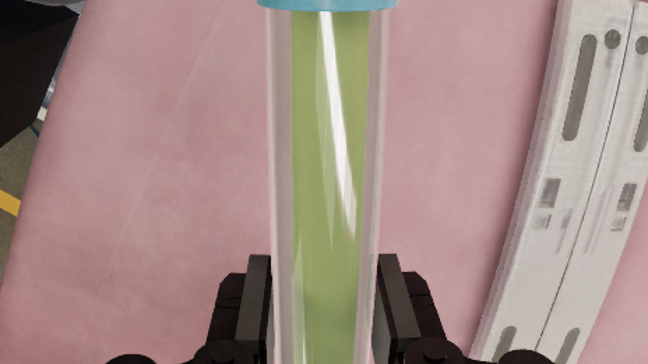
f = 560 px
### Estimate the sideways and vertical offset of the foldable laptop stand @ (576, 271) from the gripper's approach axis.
Right 12.5 centimeters, then down 5.5 centimeters.

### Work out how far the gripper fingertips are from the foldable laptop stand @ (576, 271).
15.9 centimeters.

